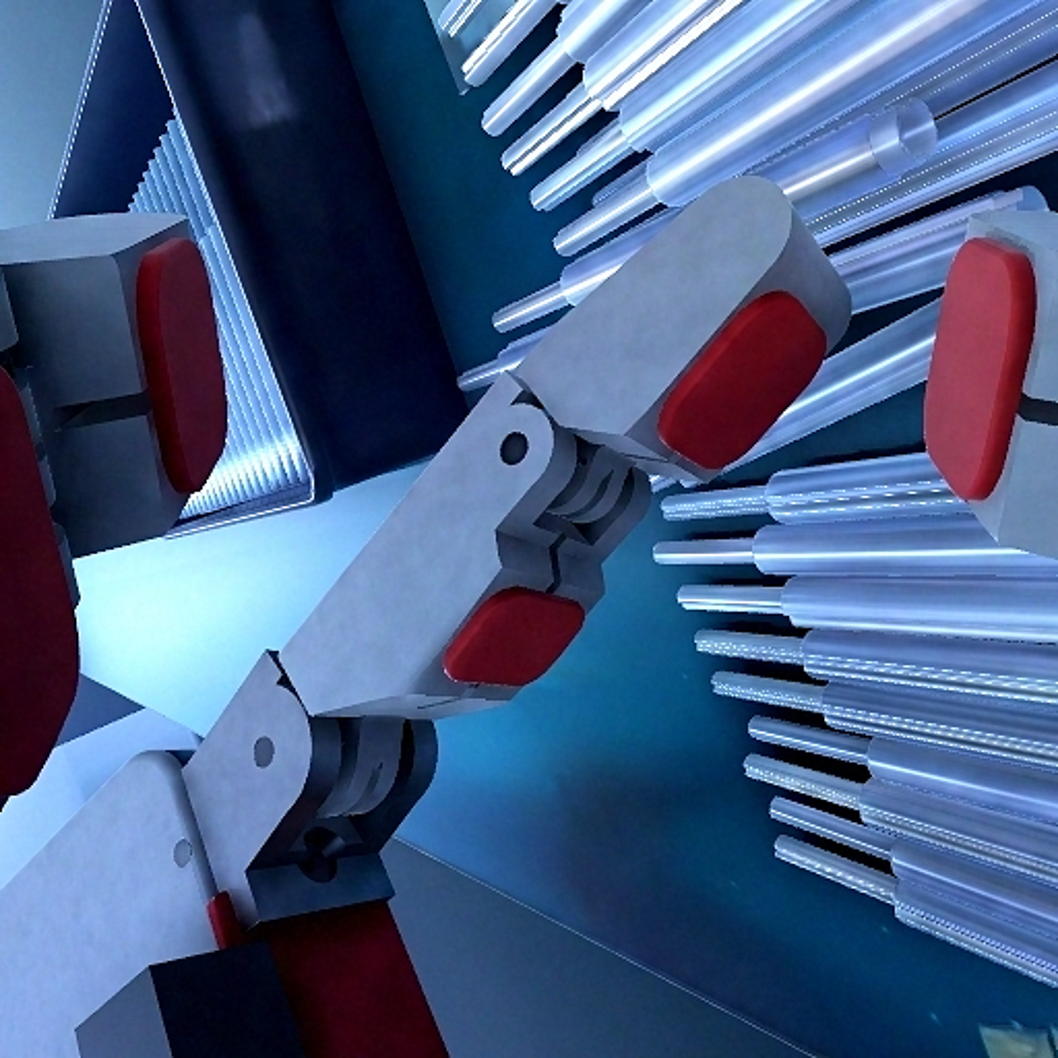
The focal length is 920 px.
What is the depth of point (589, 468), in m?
0.162
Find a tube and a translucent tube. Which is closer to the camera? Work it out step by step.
Tube: at (870, 604), depth ≈ 19.2 cm
Translucent tube: at (875, 48), depth ≈ 14.0 cm
Depths: 14.0 < 19.2
Answer: translucent tube
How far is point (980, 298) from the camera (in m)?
0.114
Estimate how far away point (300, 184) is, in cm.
28.7
